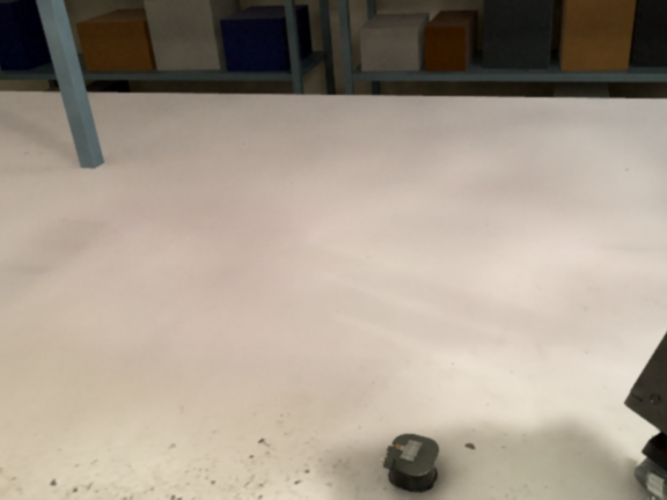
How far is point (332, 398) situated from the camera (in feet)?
1.713

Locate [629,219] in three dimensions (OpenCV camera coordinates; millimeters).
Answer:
(331, -34, 748)

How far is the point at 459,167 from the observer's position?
0.927 metres

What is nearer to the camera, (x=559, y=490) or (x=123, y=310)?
(x=559, y=490)

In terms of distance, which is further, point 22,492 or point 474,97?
point 474,97

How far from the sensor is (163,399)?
0.539 m

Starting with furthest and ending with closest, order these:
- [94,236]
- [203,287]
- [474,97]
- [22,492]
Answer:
[474,97] > [94,236] > [203,287] > [22,492]

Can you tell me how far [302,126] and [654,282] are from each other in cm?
66.8

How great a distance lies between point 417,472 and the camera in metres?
0.420

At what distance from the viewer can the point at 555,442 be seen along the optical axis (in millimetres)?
461

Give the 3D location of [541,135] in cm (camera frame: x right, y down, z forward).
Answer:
(31.4, -17.2, 101.4)

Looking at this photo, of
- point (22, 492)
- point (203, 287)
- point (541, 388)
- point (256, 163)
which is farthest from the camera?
point (256, 163)

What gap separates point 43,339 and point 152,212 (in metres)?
0.275

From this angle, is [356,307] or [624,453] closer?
[624,453]

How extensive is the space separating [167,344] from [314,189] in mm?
354

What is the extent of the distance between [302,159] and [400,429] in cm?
58.7

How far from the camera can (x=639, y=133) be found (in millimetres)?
991

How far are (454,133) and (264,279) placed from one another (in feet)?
1.609

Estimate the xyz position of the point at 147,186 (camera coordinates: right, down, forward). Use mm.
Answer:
(-255, -87, 950)

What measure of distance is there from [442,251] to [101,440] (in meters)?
0.381

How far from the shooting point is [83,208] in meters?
0.897

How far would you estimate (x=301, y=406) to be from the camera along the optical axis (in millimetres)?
517

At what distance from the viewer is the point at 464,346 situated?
1.857 feet
